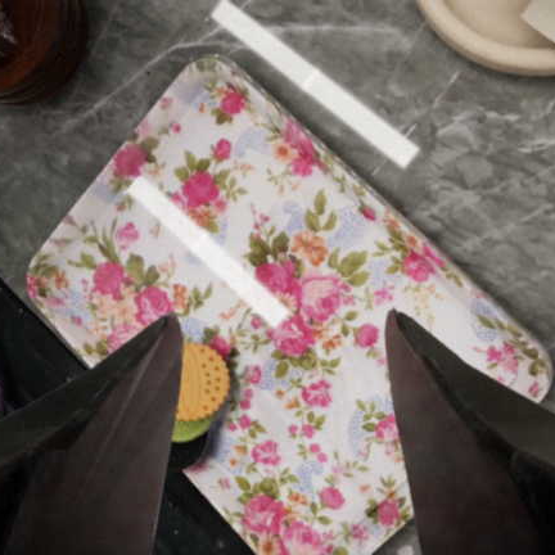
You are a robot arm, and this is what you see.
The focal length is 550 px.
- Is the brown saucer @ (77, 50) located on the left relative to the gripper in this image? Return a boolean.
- True
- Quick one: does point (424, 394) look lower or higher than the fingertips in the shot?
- Lower
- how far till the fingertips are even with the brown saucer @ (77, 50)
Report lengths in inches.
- 11.0 in
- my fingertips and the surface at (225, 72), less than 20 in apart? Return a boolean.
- True
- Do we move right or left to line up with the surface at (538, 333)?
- Right
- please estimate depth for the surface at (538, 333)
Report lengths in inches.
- 12.6 in
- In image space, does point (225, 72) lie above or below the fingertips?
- Above
